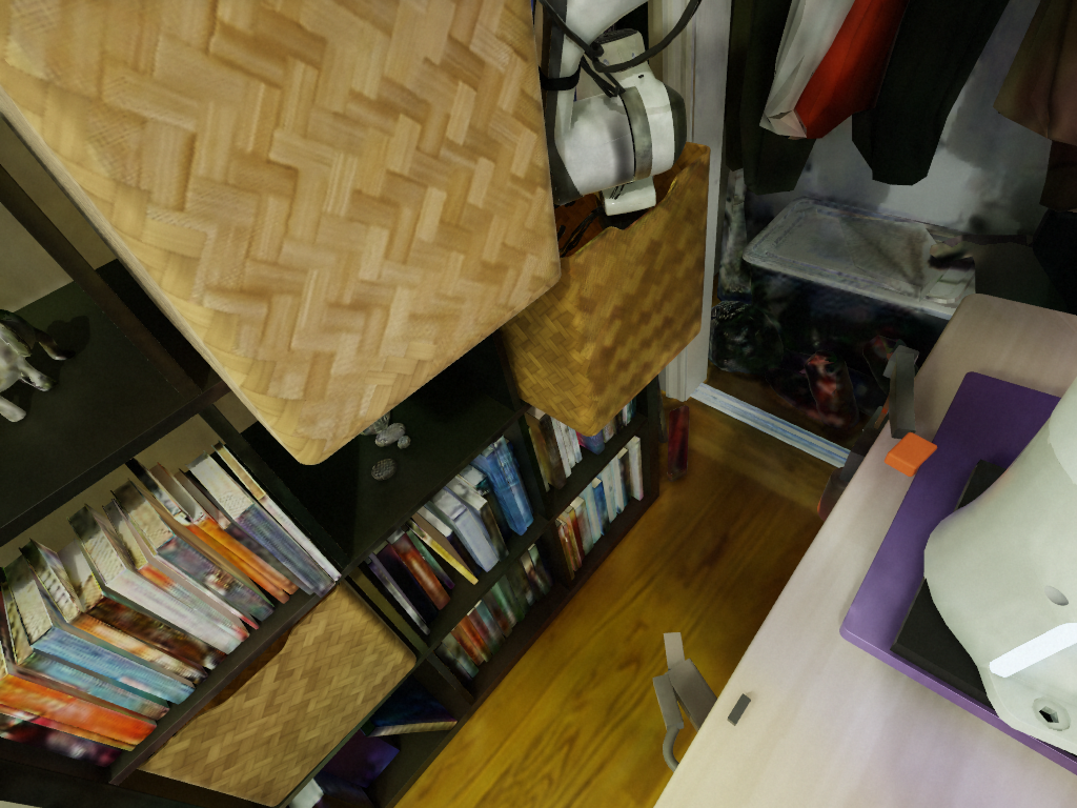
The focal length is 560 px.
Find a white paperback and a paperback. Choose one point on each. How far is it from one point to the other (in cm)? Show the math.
White paperback: pixel (126, 585), depth ≈ 59.0 cm
Paperback: pixel (163, 499), depth ≈ 63.0 cm
Gap in the image plane ≈ 8.4 cm
Depth gap = 63.0 - 59.0 = 4.0 cm
Distance = √(gap in the image plane² + depth gap²) = √(8.4² + 4.0²) = 9.3 cm
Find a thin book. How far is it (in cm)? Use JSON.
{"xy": [42, 720], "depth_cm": 57.5}
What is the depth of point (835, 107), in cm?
107.1
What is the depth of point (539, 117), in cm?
45.0
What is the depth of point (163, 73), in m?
0.27
